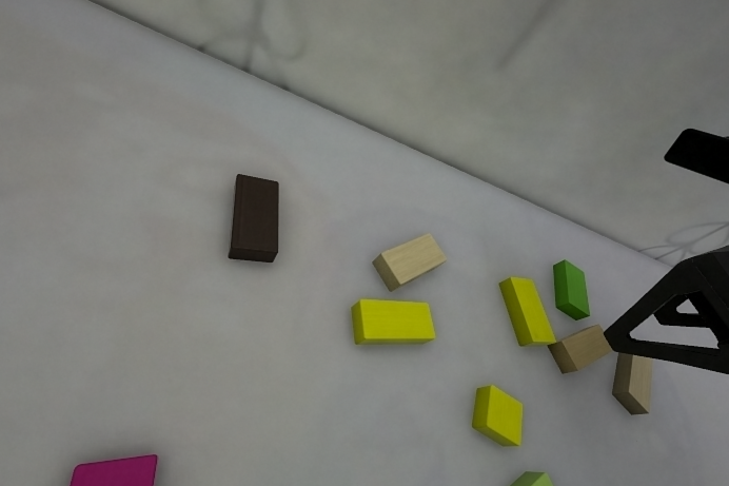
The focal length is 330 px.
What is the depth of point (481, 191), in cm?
37.0
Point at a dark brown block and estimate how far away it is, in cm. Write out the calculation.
Pixel: (259, 212)
Endpoints: (231, 216), (279, 220)
Apparent size = sqrt((279 - 231)^2 + (220 - 216)^2) = 48 px
Actual size ≈ 2.9 cm
Distance = focal length * actual size / apparent size = 330 * 2.9 / 48 = 19.9 cm
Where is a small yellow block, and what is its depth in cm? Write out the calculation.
Pixel: (490, 404)
Endpoints: (473, 414), (522, 417)
Apparent size = sqrt((522 - 473)^2 + (417 - 414)^2) = 49 px
Actual size ≈ 3.3 cm
Distance = focal length * actual size / apparent size = 330 * 3.3 / 49 = 22.2 cm
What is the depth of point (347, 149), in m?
0.30
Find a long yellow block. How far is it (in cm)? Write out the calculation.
Pixel: (371, 324)
Endpoints: (392, 300), (392, 344)
Apparent size = 344 - 300 = 44 px
Actual size ≈ 2.9 cm
Distance = focal length * actual size / apparent size = 330 * 2.9 / 44 = 21.8 cm
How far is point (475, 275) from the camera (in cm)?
29.5
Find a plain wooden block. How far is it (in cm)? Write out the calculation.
Pixel: (417, 260)
Endpoints: (400, 244), (418, 277)
Apparent size = sqrt((418 - 400)^2 + (277 - 244)^2) = 38 px
Actual size ≈ 2.8 cm
Distance = focal length * actual size / apparent size = 330 * 2.8 / 38 = 24.3 cm
